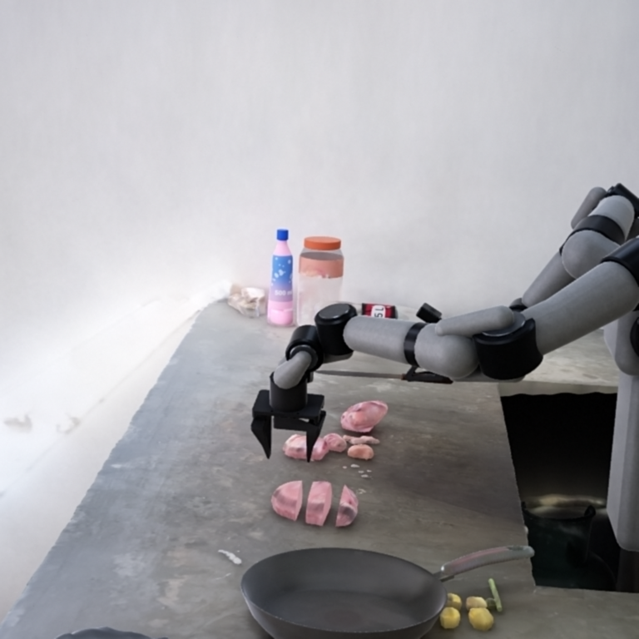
> how far away is the point at (334, 338) from the dark grey pan seen at (341, 592)
~1.2 ft
> i need the depth for the dark grey pan seen at (341, 592)
~6.8 ft
> Is the gap between the camera and the point at (334, 338) smaller than 4 ft? True or false?
false
